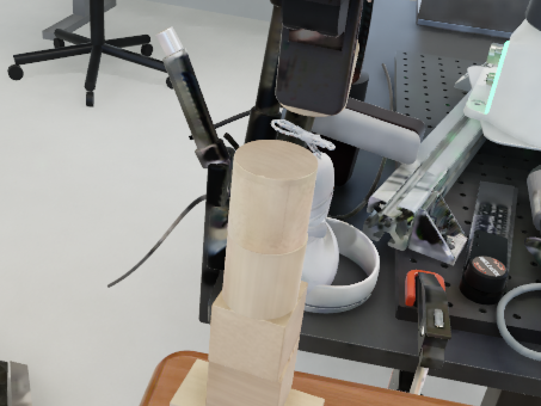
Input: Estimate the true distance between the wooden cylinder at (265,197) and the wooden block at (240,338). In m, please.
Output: about 0.065 meters
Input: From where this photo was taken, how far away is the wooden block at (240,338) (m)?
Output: about 0.259 meters
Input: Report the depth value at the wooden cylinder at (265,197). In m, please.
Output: about 0.223 meters
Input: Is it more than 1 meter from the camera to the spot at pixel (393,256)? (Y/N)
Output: N
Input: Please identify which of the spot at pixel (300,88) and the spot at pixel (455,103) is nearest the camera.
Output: the spot at pixel (300,88)
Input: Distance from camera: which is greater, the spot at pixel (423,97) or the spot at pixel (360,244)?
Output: the spot at pixel (423,97)
